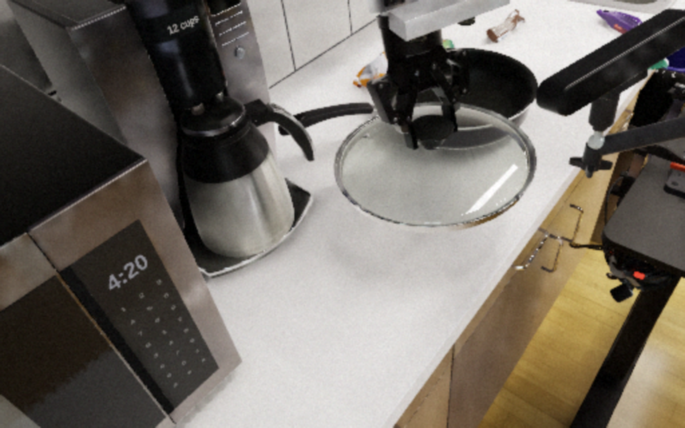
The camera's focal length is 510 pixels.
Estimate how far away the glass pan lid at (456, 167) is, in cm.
69.1
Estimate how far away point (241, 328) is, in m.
0.666
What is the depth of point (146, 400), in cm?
50.3
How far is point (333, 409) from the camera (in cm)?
57.4
